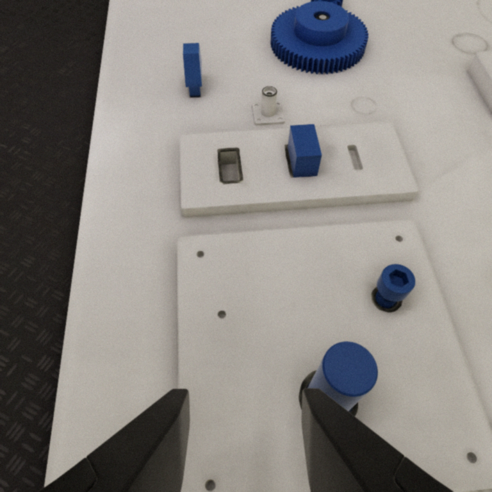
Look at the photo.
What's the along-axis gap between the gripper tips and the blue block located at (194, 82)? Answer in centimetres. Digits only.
16.5
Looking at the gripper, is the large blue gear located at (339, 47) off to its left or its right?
right
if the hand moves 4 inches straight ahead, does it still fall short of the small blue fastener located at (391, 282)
no
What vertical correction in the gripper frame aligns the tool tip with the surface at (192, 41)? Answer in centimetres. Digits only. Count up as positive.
13.5
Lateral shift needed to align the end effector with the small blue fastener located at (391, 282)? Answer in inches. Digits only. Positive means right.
2.2
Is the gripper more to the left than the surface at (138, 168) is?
no
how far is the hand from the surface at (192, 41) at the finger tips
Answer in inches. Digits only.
10.0
